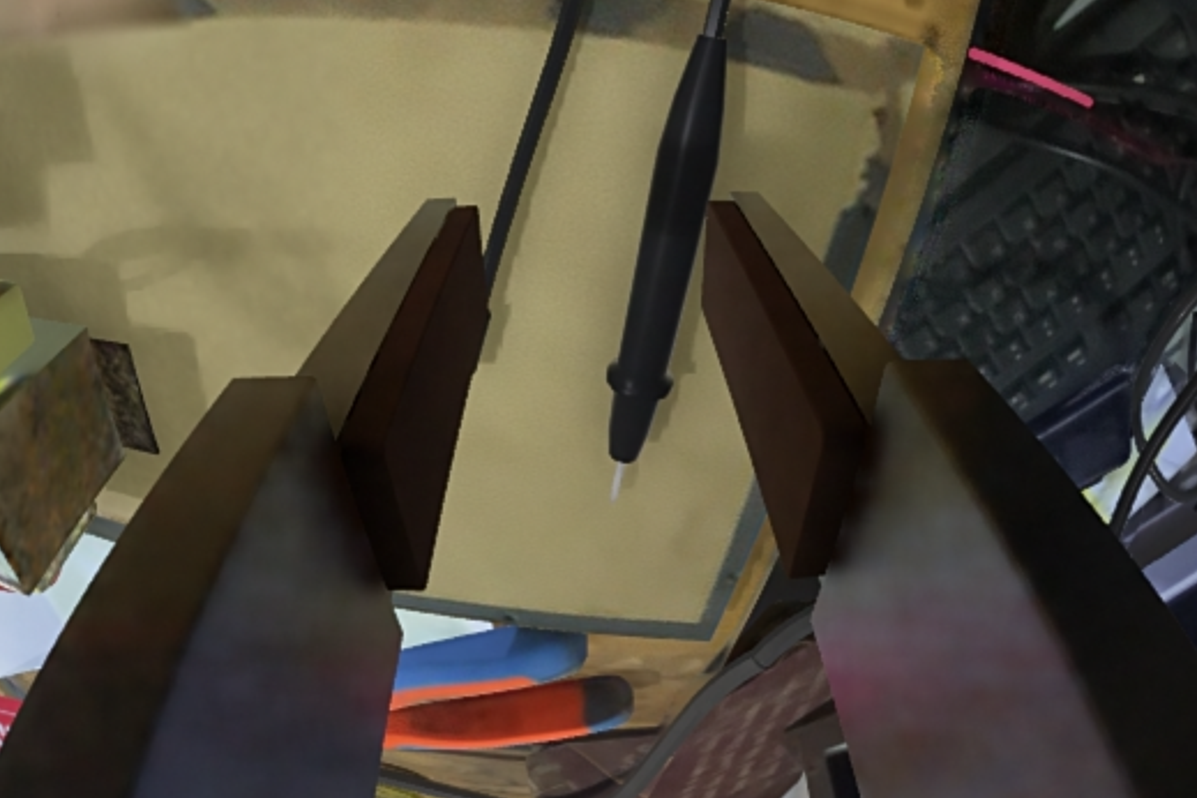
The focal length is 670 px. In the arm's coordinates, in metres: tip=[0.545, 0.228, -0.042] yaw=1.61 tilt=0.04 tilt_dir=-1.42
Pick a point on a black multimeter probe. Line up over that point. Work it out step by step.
Black multimeter probe: at (658, 289)
Where the gripper would land: (600, 161)
Offset right in the picture ≈ 0.010 m
Offset up in the picture ≈ -0.021 m
Picture right, in the arm's axes = (cos(yaw), sin(yaw)) = (cos(1.61), sin(1.61)) = (-0.039, 0.999)
Picture up, in the arm's axes = (-sin(yaw), cos(yaw)) = (-0.999, -0.039)
Move = offset right × picture right + offset up × picture up = 0.010 × (-0.039, 0.999) + (-0.021) × (-0.999, -0.039) = (0.021, 0.011) m
Target = tip + move = (0.545, 0.228) + (0.021, 0.011) = (0.566, 0.239) m
Length of the move = √(0.021² + 0.011²) = 0.024 m
Lined up before the move (within 0.02 m)? 0.024 ≥ 0.02, so no
